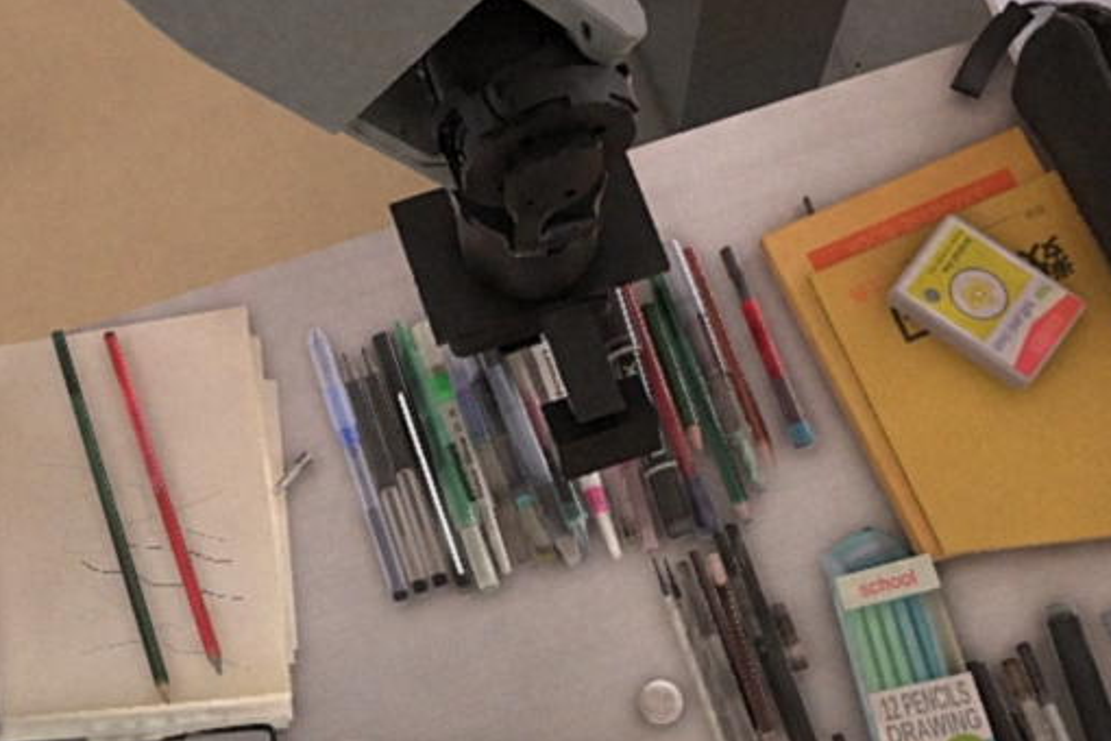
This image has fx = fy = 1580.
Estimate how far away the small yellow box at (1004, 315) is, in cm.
71.5
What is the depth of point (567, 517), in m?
0.725
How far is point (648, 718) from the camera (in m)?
0.710
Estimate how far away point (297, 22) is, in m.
0.481
